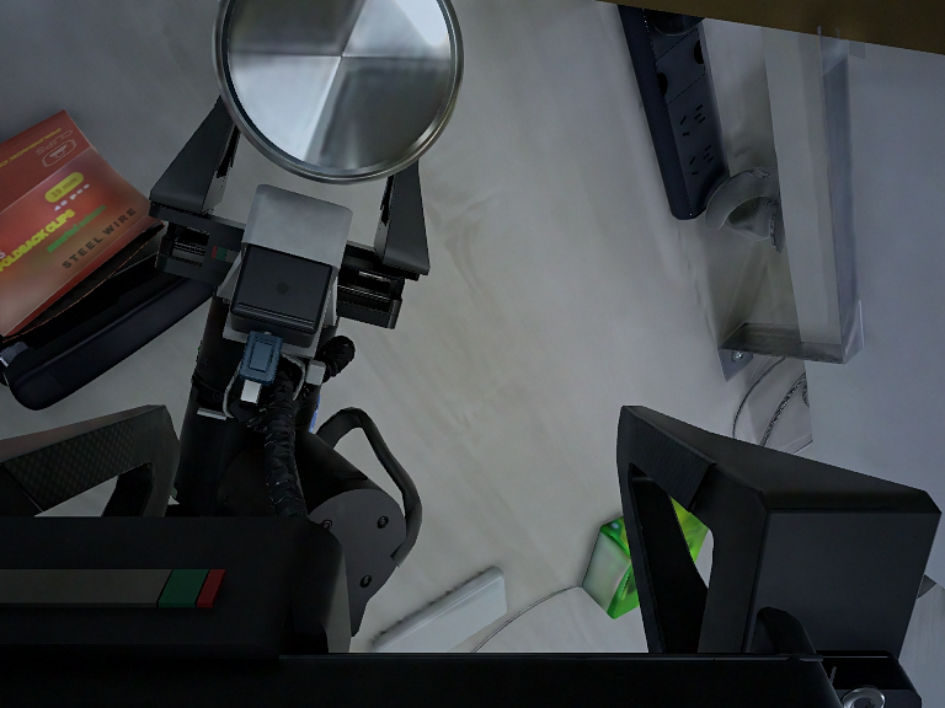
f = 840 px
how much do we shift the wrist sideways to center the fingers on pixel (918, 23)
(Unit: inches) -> 9.4 in to the right
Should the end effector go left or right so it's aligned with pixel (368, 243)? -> Left
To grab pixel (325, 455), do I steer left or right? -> Left
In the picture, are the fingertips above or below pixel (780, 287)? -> Below
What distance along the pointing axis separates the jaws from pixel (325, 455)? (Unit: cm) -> 13.7 cm
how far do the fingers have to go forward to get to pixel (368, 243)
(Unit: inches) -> 15.5 in
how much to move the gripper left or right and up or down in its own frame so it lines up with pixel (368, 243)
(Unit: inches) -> 2.2 in to the left, 3.5 in down
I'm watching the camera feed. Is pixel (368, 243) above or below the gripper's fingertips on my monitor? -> Above
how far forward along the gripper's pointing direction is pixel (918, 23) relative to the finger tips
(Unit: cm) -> 29.5 cm
